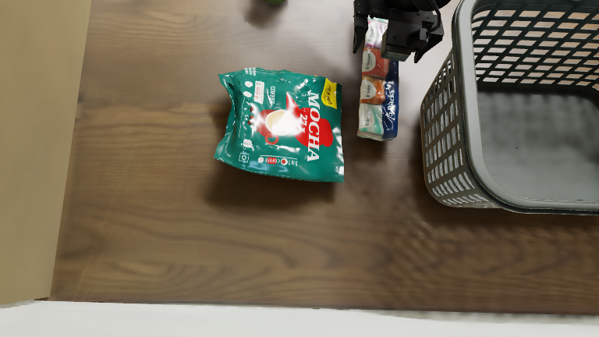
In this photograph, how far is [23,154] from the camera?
58.9 centimetres

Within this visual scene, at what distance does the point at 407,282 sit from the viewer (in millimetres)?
733

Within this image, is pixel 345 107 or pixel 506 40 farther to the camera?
pixel 506 40

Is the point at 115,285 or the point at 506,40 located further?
the point at 506,40

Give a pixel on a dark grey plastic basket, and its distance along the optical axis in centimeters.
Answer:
[491, 136], 77.7 centimeters

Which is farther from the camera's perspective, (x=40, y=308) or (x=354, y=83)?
(x=354, y=83)

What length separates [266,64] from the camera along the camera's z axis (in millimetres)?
803

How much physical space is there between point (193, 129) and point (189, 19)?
0.219 m

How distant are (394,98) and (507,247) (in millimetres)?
333

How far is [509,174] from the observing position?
763 mm

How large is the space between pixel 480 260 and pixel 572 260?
170 millimetres

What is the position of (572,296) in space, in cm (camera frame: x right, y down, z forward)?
(47.8, 22.5, 74.9)

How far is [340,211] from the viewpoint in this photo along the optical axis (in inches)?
29.59

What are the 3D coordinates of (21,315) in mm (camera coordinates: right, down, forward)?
(-328, 173, 504)

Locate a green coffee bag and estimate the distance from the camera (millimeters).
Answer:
(272, 143), 684 millimeters

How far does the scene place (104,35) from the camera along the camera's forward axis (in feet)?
2.598

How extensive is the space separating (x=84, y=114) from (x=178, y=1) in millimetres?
276

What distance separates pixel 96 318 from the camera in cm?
50.2

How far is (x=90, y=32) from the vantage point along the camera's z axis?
0.791 meters
